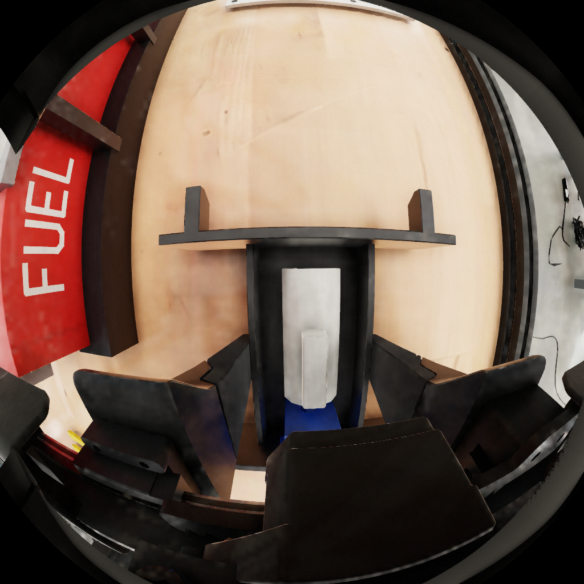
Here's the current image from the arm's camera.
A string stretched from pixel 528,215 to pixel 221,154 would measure 190 millimetres.
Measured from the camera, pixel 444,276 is 115 millimetres away.
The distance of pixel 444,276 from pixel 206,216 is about 123 millimetres.
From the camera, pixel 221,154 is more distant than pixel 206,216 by 25 millimetres.
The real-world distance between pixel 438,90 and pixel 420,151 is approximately 65 millimetres.
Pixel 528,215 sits 94 millimetres from the camera.
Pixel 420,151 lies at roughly 107 millimetres from the camera.
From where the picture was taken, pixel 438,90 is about 101 millimetres away.
